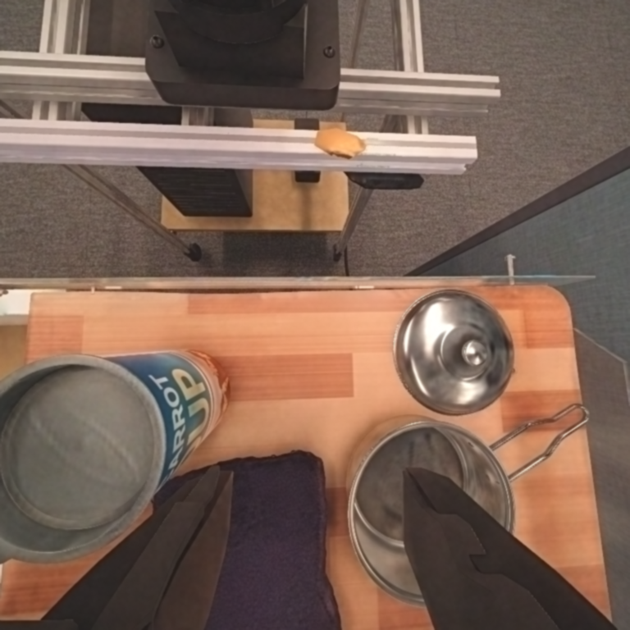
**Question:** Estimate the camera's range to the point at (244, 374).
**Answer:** about 6.1in

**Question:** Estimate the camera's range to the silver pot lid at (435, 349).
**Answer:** about 6.0in

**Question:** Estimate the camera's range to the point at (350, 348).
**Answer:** about 6.4in

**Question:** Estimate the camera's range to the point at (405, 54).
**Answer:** about 8.4in

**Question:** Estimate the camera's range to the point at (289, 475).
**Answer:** about 5.6in

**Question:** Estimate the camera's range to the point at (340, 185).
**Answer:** about 21.8in

